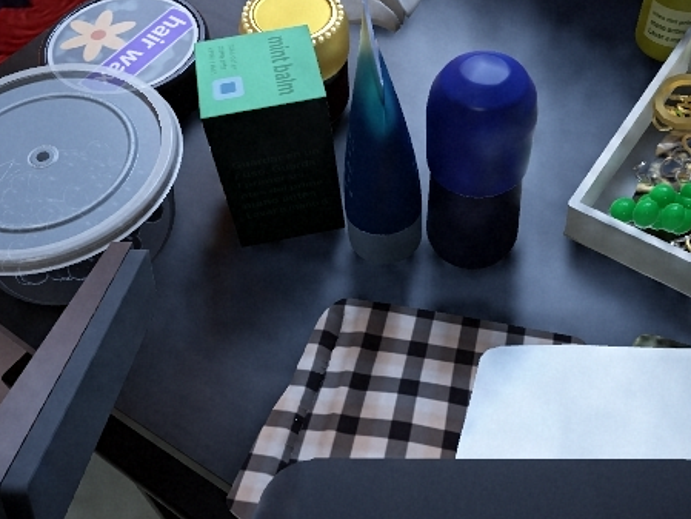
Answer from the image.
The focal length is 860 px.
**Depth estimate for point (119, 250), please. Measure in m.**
roughly 0.144 m

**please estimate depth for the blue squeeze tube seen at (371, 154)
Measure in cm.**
roughly 32.5 cm

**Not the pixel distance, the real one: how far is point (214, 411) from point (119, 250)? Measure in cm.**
roughly 22.1 cm

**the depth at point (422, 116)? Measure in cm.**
roughly 44.2 cm

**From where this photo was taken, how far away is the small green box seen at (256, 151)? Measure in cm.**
roughly 35.5 cm

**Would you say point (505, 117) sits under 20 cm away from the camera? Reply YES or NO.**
NO

